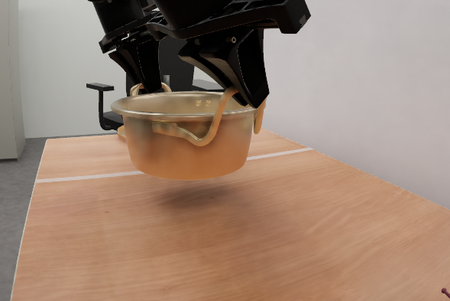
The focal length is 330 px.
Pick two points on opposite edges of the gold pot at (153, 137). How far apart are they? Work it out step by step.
True size ≈ 13.6 cm
Edge pixels: (124, 129), (255, 134)
Apparent size = √((255 − 124)² + (134 − 129)²) = 131 px
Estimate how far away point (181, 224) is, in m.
0.304
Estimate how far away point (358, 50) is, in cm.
41.7
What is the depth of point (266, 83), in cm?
26.2
